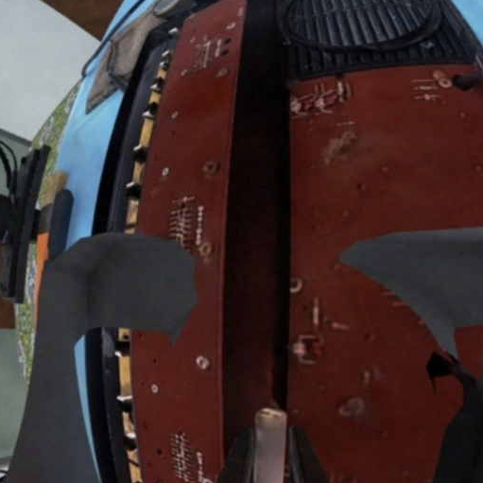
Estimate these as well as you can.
if the hand moves 2.1 inches straight ahead, does it still fall short of the black screwdriver @ (60, 212)
Answer yes or no. Yes.
hmm, the black screwdriver @ (60, 212)... left of my hand or right? left
